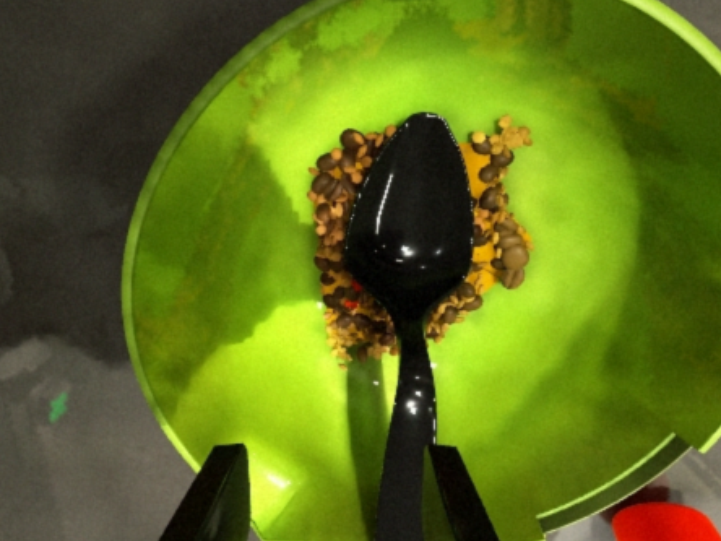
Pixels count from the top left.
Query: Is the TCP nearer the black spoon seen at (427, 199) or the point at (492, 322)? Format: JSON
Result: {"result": "black spoon seen at (427, 199)"}
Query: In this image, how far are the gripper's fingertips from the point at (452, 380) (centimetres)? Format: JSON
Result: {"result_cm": 12.4}
